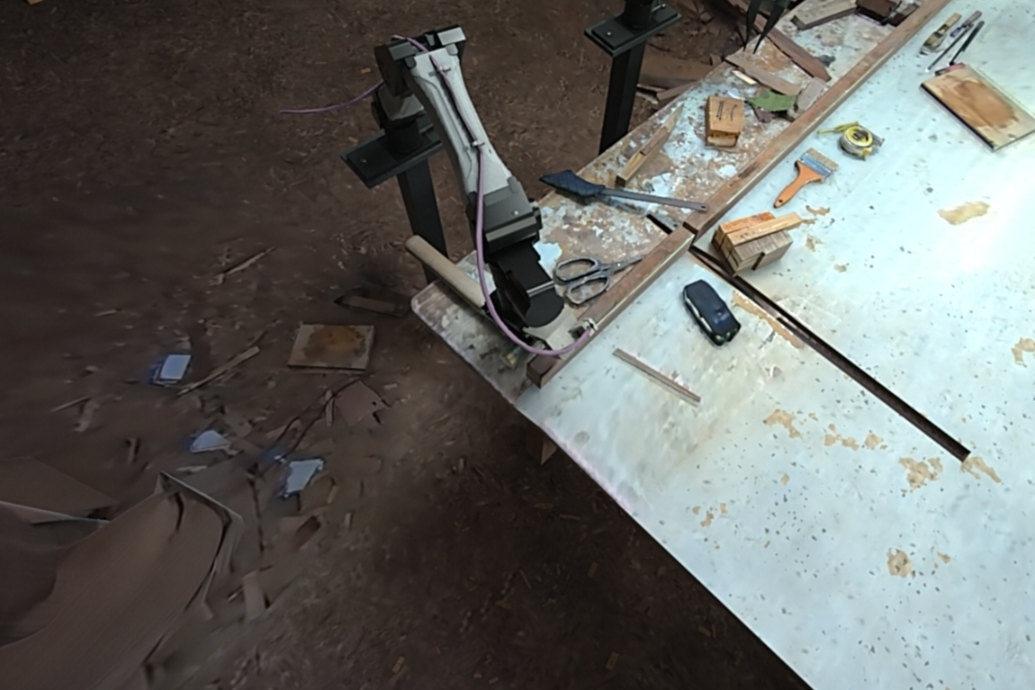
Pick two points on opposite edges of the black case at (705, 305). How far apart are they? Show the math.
Real size ≈ 12.1 cm
Edges: (690, 283), (731, 340)
Size in pixels = √((731 - 690)² + (340 - 283)²) = 70 px
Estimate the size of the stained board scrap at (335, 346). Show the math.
Real size ≈ 21.7 cm
Edges: (294, 344), (370, 348)
Size in pixels = √((370 - 294)² + (348 - 344)²) = 76 px
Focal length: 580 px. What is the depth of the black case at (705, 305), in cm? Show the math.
Distance from the camera = focal length × real size / size in pixels = 580 × 12.1 / 70 = 100.3 cm
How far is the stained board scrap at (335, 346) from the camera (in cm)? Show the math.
Distance from the camera = focal length × real size / size in pixels = 580 × 21.7 / 76 = 165.6 cm
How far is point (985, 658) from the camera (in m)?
0.78
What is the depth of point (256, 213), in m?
1.95
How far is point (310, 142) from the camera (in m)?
2.12
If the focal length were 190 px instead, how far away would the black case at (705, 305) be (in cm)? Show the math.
Distance from the camera = focal length × real size / size in pixels = 190 × 12.1 / 70 = 32.8 cm
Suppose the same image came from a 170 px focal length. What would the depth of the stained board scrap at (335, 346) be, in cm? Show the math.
Distance from the camera = focal length × real size / size in pixels = 170 × 21.7 / 76 = 48.5 cm
